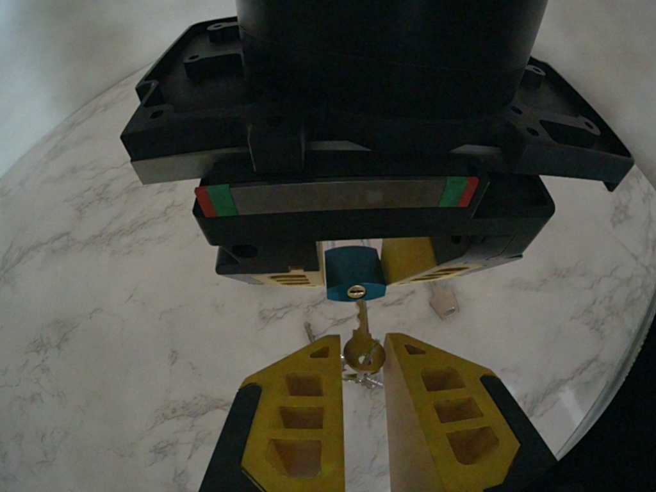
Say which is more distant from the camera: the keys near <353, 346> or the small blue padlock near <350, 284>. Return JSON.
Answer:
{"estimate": "small blue padlock"}
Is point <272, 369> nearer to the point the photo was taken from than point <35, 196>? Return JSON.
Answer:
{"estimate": true}
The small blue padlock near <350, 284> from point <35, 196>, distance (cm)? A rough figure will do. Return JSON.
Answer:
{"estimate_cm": 45}
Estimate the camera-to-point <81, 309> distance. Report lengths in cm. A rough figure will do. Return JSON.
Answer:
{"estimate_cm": 24}
